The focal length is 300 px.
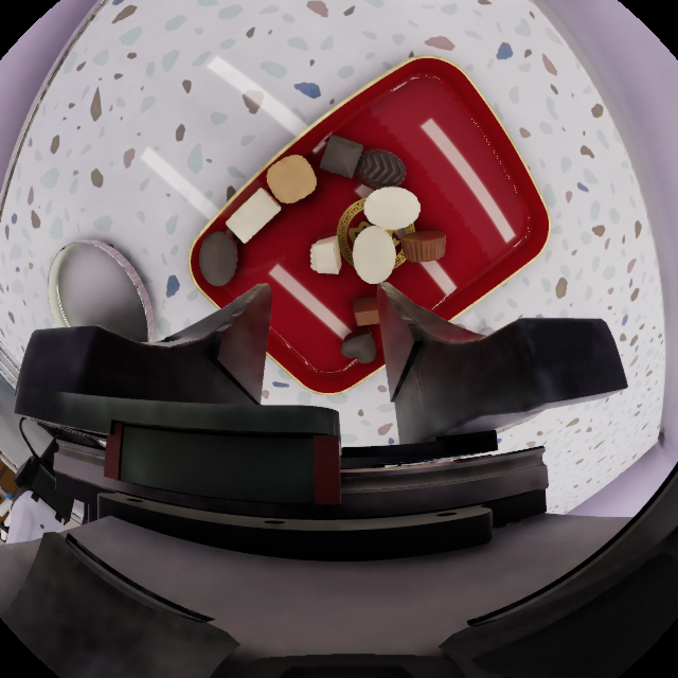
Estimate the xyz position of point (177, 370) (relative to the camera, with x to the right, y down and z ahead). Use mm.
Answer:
(-37, 7, 63)

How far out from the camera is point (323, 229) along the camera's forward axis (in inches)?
7.87

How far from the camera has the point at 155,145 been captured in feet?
0.539

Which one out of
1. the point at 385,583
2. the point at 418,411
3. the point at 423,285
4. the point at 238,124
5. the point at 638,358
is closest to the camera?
the point at 385,583

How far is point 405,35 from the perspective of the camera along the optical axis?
0.129m

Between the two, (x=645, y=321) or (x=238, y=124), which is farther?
(x=645, y=321)

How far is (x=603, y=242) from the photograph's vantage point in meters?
0.197

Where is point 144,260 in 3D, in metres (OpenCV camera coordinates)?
(-0.161, -0.065, 0.209)

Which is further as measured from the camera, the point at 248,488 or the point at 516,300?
the point at 516,300

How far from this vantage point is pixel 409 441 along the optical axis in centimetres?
10.5

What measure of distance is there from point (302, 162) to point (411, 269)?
108 mm

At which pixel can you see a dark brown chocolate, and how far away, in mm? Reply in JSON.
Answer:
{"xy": [380, 163], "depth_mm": 164}

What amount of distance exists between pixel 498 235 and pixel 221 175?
8.20 inches

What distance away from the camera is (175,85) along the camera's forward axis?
0.142 meters

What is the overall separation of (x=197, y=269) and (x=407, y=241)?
148 mm

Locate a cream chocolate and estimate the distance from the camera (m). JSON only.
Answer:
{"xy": [251, 221], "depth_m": 0.186}

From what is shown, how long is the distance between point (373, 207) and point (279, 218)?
0.066 meters

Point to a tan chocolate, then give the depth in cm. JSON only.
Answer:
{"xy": [297, 180], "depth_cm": 16.5}

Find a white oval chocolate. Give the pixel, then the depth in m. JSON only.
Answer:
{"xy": [404, 207], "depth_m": 0.176}

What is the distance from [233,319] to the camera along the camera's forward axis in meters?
0.096

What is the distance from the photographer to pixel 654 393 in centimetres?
30.3
